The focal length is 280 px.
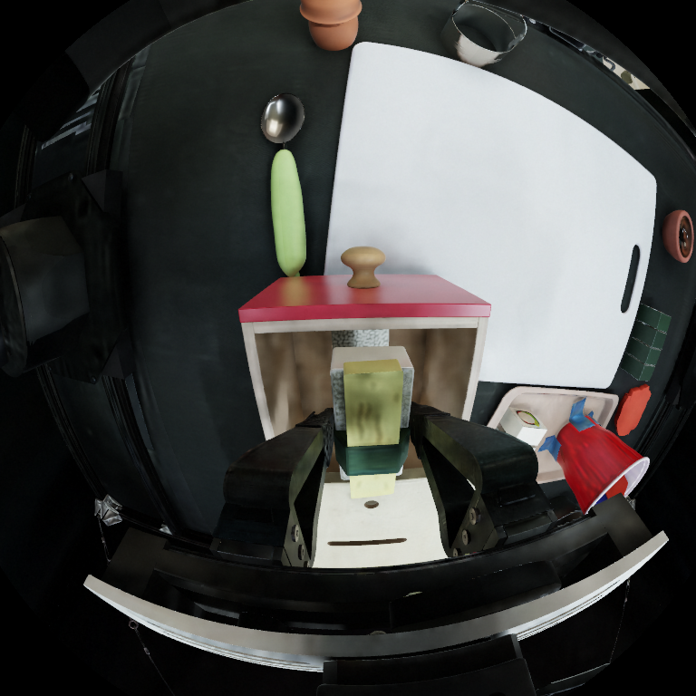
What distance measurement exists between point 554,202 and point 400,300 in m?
0.190

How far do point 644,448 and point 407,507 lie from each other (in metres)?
0.583

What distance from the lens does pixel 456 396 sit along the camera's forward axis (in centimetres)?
15.1

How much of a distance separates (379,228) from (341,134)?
7.7cm

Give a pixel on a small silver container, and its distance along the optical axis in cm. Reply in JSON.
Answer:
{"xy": [472, 58], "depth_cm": 12.0}

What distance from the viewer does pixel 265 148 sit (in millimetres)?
167

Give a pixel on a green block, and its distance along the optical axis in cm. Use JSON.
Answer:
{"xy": [652, 340], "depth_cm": 19.3}

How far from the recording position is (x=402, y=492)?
149 millimetres

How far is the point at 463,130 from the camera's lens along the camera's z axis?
155 millimetres

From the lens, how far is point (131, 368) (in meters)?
0.214

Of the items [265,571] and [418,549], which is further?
[418,549]

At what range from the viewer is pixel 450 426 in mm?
98

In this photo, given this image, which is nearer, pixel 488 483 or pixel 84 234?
pixel 488 483

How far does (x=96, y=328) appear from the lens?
178 millimetres

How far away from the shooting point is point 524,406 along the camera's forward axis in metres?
0.256

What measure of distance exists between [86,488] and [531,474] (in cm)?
61.6

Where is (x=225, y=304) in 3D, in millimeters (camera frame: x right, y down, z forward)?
(-100, -36, 215)

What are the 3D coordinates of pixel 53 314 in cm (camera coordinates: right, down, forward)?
(-22.2, -2.5, 12.9)
